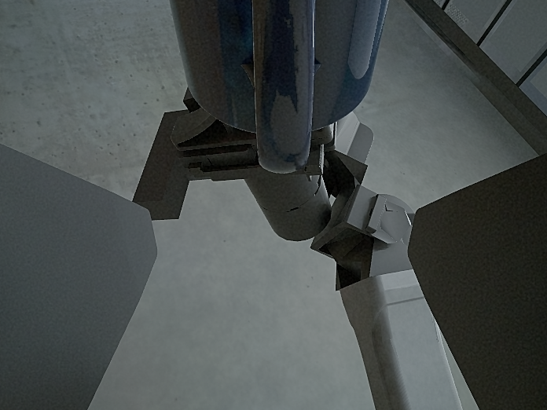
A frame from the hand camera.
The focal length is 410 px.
Q: Is the surface at (357, 261) or the surface at (254, 326) the nearer one?
A: surface at (357, 261)
Q: Is the surface at (143, 41) or the surface at (313, 112) the nearer one?
A: surface at (313, 112)
Q: Is the surface at (211, 163) or the surface at (405, 170) the nearer one?
A: surface at (211, 163)
Q: Give me the depth of the surface at (277, 281). (Unit: mm)
A: 925
